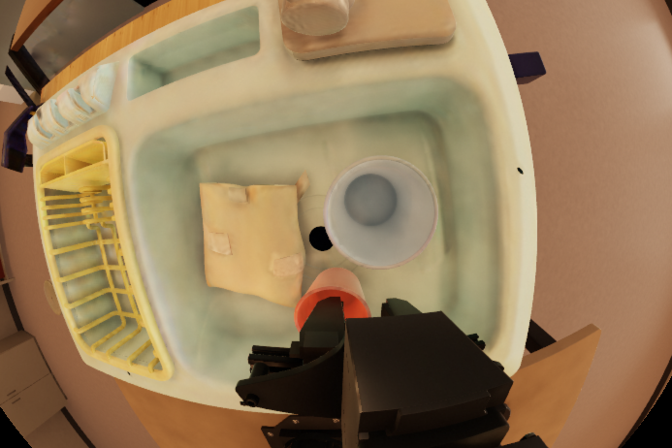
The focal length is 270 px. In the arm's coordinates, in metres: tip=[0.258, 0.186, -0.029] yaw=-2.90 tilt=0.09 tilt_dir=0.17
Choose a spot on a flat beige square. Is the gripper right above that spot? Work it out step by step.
Flat beige square: pixel (263, 242)
Going straight down, the gripper lands at: (359, 289)
Offset right in the image ≈ -0.063 m
Offset up in the image ≈ 0.033 m
Image right, in the arm's axes = (cos(yaw), sin(yaw)) = (cos(-2.90), sin(-2.90)) = (-0.971, -0.239)
Image up, in the arm's axes = (-sin(yaw), cos(yaw)) = (0.239, -0.971)
Move = offset right × image right + offset up × image up = -0.063 × (-0.971, -0.239) + 0.033 × (0.239, -0.971) = (0.069, -0.017) m
New position = tip + move = (0.258, 0.186) + (0.069, -0.017) = (0.327, 0.169) m
Distance to move = √(0.069² + (-0.017)²) = 0.071 m
Lined up (within 0.02 m)? 0.071 ≥ 0.02, so no
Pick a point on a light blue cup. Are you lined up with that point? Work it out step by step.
Light blue cup: pixel (372, 211)
Going straight down, the gripper lands at: (359, 289)
Offset right in the image ≈ 0.007 m
Offset up in the image ≈ 0.053 m
Image right, in the arm's axes = (cos(yaw), sin(yaw)) = (cos(-2.90), sin(-2.90)) = (-0.971, -0.239)
Image up, in the arm's axes = (-sin(yaw), cos(yaw)) = (0.239, -0.971)
Move = offset right × image right + offset up × image up = 0.007 × (-0.971, -0.239) + 0.053 × (0.239, -0.971) = (0.006, -0.053) m
New position = tip + move = (0.258, 0.186) + (0.006, -0.053) = (0.264, 0.133) m
Distance to move = √(0.006² + (-0.053)²) = 0.053 m
Lined up (within 0.02 m)? 0.053 ≥ 0.02, so no
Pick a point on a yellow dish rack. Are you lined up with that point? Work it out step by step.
Yellow dish rack: pixel (83, 174)
Going straight down, the gripper lands at: (359, 289)
Offset right in the image ≈ -0.192 m
Offset up in the image ≈ 0.079 m
Image right, in the arm's axes = (cos(yaw), sin(yaw)) = (cos(-2.90), sin(-2.90)) = (-0.971, -0.239)
Image up, in the arm's axes = (-sin(yaw), cos(yaw)) = (0.239, -0.971)
Move = offset right × image right + offset up × image up = -0.192 × (-0.971, -0.239) + 0.079 × (0.239, -0.971) = (0.205, -0.031) m
New position = tip + move = (0.258, 0.186) + (0.205, -0.031) = (0.463, 0.155) m
Distance to move = √(0.205² + (-0.031)²) = 0.207 m
Lined up (within 0.02 m)? 0.207 ≥ 0.02, so no
